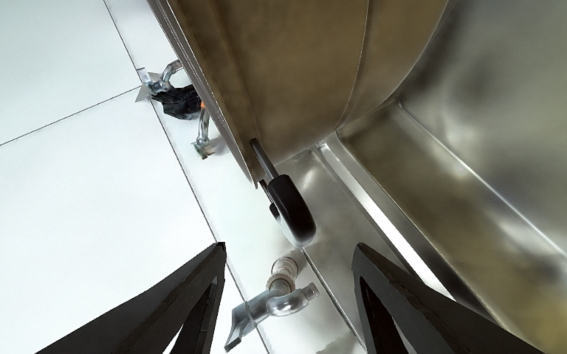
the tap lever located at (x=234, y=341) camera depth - 16.9 cm
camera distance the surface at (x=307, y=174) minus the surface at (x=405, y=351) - 35.6 cm
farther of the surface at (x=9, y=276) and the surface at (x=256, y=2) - the surface at (x=9, y=276)
